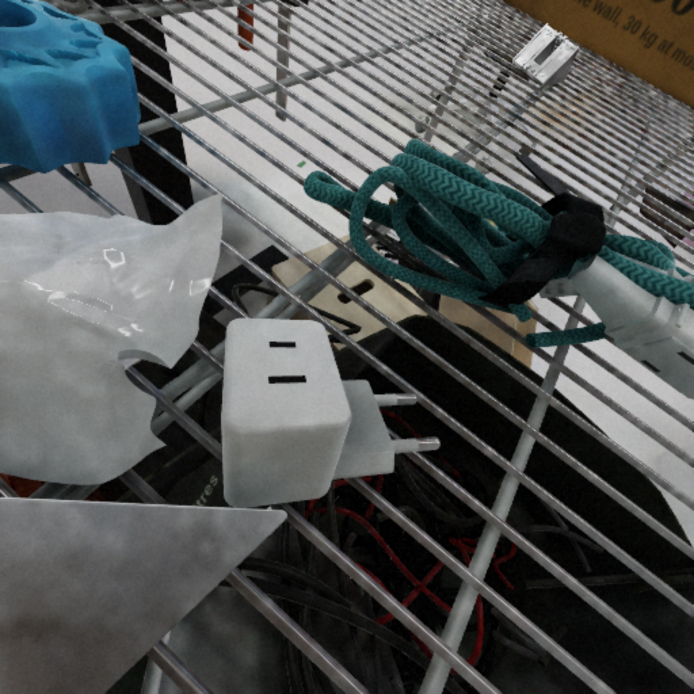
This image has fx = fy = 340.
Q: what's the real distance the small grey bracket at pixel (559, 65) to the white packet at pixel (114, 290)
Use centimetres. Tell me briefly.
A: roughly 42.4 centimetres
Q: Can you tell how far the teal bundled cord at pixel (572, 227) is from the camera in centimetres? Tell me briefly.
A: Close to 11.9 centimetres.
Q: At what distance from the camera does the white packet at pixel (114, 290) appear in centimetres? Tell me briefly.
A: Somewhere near 8.1 centimetres.
